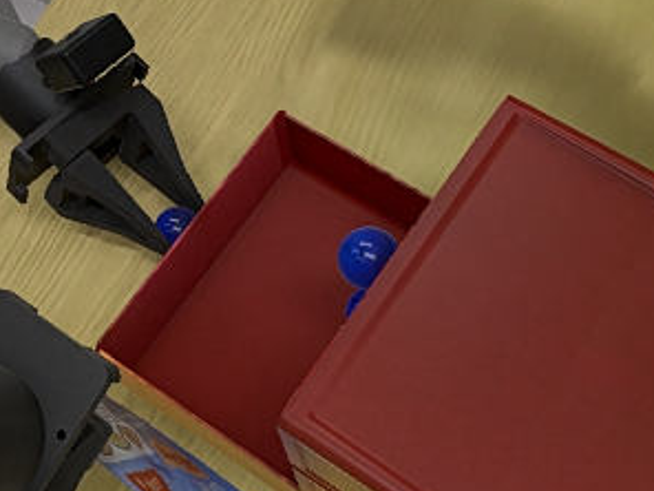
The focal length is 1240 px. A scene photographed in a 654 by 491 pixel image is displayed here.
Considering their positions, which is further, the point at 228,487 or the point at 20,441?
the point at 228,487

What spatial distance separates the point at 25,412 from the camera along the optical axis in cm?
45.9

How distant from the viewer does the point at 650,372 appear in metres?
0.52

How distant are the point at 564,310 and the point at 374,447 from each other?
0.10m

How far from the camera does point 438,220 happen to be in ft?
1.82

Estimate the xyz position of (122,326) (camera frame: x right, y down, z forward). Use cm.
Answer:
(-11.8, 4.7, 71.7)

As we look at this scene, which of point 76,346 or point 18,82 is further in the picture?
point 18,82

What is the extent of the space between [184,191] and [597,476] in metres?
0.34

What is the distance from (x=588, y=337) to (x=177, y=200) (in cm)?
31.8

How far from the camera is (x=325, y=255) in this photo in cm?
78.7

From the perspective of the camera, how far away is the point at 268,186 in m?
0.80

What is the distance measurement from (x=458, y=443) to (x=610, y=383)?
69mm

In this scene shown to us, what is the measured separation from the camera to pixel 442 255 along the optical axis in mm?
549

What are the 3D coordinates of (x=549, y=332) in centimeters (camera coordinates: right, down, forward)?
(9.5, 3.7, 53.3)

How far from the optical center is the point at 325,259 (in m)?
0.79

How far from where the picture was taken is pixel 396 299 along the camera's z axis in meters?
0.54

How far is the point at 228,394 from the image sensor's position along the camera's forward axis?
2.476 feet

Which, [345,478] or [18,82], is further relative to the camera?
[18,82]

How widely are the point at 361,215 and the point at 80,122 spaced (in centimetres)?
18.9

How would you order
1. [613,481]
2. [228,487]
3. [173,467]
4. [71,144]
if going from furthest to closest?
[71,144] → [228,487] → [173,467] → [613,481]

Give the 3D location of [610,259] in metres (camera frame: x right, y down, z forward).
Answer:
(0.124, 0.006, 0.544)

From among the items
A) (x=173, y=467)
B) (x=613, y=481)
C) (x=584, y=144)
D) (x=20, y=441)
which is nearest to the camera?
(x=20, y=441)

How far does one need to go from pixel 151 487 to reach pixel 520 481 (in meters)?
0.16
